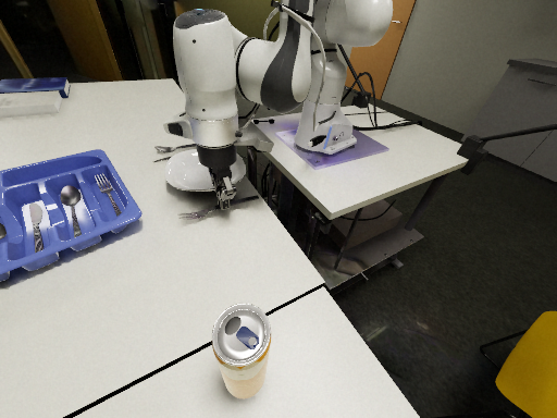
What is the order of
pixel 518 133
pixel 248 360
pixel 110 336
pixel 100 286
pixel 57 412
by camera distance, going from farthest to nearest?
pixel 518 133 > pixel 100 286 > pixel 110 336 > pixel 57 412 > pixel 248 360

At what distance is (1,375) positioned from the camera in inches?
11.87

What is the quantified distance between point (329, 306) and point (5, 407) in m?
0.446

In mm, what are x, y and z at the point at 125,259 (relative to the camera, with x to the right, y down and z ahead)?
(-296, 98, 442)

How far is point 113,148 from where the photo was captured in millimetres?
738

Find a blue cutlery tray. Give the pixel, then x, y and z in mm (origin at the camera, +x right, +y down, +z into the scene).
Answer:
(14, 207), at (-572, -4, 495)

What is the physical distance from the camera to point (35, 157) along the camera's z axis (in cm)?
67.0

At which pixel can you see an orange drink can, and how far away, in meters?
(238, 344), 0.213 meters

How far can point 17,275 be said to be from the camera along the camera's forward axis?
402 mm

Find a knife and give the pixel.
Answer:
[37, 221]

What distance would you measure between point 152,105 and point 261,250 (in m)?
0.956

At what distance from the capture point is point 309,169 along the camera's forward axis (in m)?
0.695

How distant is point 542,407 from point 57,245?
1.119 m

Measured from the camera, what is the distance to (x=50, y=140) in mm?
744

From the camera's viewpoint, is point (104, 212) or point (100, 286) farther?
point (104, 212)

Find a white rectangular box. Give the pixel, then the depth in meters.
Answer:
(51, 102), 0.888 meters

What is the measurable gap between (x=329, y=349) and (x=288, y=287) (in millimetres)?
117

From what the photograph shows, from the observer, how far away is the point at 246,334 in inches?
8.59

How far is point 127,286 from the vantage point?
40.3 centimetres

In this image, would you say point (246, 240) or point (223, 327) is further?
point (246, 240)

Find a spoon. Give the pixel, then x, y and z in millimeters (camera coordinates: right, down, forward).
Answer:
[70, 192], at (-507, -41, 556)

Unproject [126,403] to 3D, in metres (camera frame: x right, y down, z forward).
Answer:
(-0.193, 0.247, 0.290)
